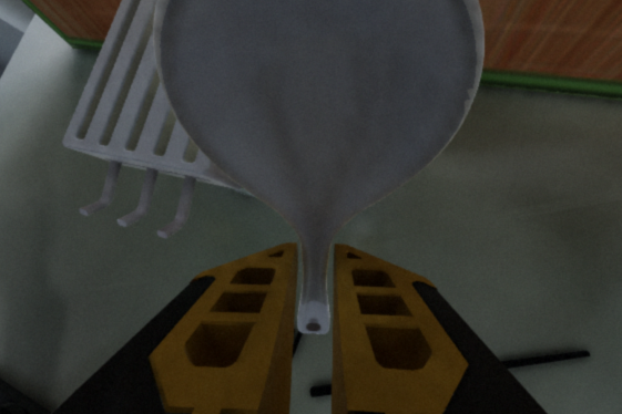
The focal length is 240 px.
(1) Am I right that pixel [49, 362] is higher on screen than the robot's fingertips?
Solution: No.
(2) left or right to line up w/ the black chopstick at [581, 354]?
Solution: Right.
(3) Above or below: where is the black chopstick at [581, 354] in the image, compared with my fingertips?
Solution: Below.
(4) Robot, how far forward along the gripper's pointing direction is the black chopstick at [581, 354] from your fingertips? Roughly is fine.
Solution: Approx. 0.04m.
